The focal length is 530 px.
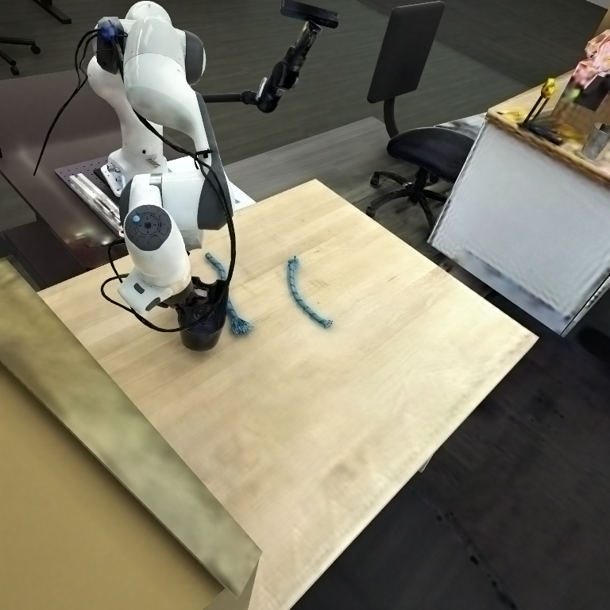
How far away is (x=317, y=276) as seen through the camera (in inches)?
54.24

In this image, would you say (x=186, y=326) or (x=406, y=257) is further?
(x=406, y=257)

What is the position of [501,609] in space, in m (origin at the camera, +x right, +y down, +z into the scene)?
(0.635, 0.985, 1.724)

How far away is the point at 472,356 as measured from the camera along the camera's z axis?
1.285 meters

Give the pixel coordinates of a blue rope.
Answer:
[292,263]

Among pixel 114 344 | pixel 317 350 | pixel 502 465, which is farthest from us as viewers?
pixel 502 465

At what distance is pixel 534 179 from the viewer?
2372mm

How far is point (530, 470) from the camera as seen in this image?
211.6 cm

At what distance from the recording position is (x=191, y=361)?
43.86 inches

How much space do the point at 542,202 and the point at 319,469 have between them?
1.897 metres

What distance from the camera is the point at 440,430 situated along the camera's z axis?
111.5cm

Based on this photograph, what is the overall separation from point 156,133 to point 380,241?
74.8cm

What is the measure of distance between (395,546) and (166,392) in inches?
45.07

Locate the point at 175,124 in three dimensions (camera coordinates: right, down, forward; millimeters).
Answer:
(-231, -324, 955)

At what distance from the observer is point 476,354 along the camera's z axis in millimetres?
1292

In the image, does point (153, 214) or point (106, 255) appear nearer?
point (153, 214)

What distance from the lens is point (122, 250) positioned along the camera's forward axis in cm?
149.9

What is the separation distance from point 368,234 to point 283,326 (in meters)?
0.464
